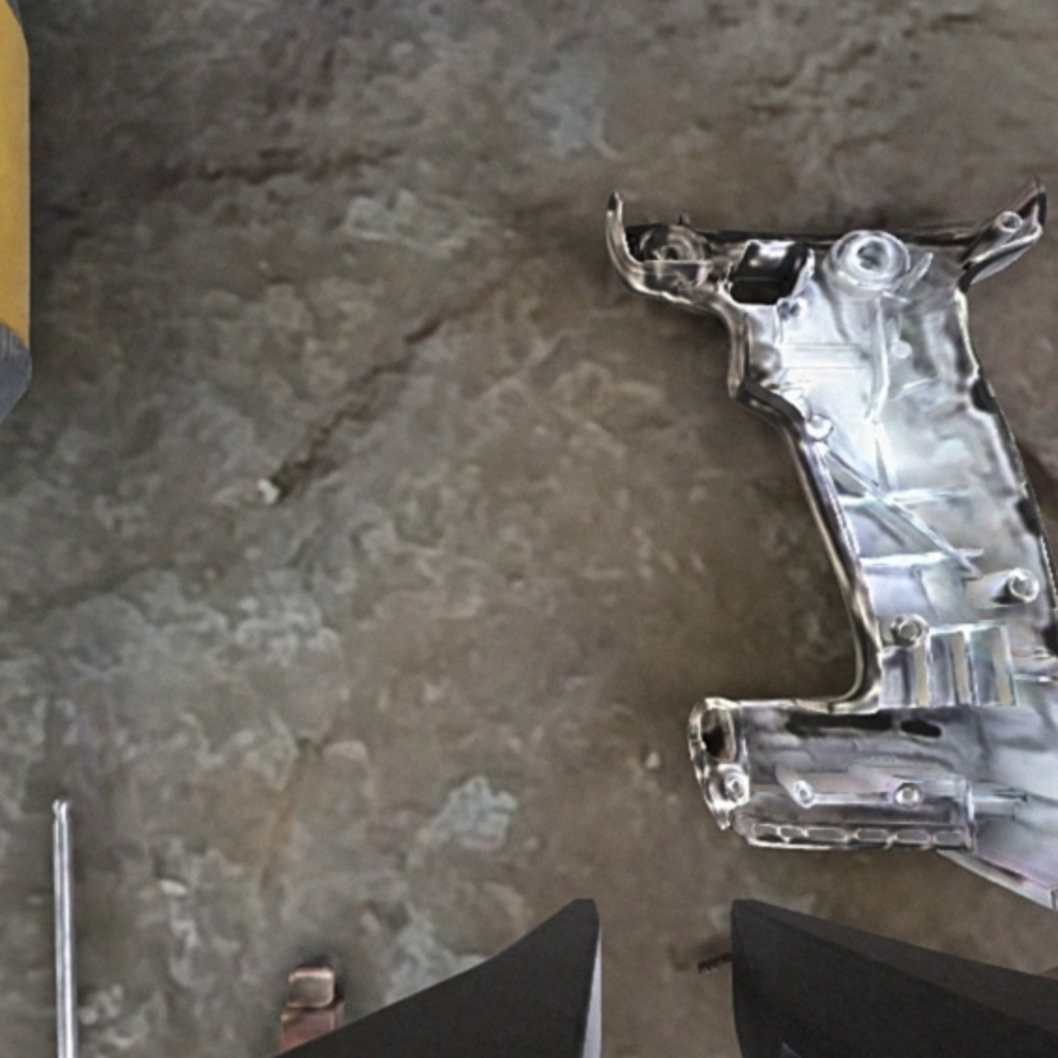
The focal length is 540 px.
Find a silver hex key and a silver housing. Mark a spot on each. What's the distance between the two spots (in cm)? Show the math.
Silver hex key: pixel (68, 972), depth ≈ 12.3 cm
Silver housing: pixel (1030, 815), depth ≈ 11.3 cm
Gap across the image ≈ 21.4 cm
Depth gap = 12.3 − 11.3 = 1.0 cm
Straight-line distance = √(gap across the image² + depth gap²) = √(21.4² + 1.0²) = 21.4 cm
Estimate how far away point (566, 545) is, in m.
0.14
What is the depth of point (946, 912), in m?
0.13
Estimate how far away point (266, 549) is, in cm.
13.5
